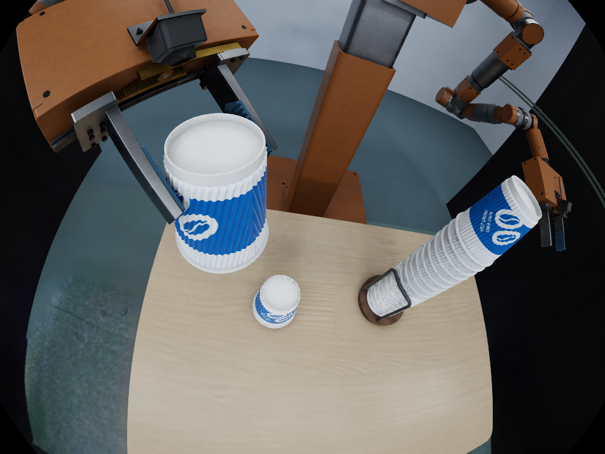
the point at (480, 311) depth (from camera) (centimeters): 50.1
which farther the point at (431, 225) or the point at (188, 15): point at (431, 225)
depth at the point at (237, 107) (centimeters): 14.0
